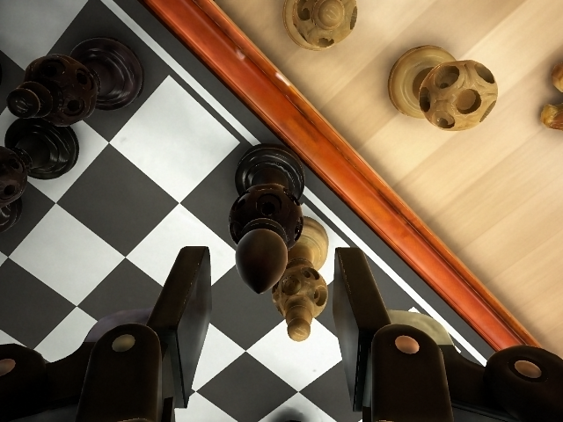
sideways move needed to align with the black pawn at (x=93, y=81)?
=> 0.057 metres to the left
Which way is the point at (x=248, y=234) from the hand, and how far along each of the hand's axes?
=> 0.007 metres to the left, 0.006 metres up, 0.012 metres forward
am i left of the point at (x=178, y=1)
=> No
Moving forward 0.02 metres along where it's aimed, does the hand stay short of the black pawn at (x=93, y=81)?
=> Yes
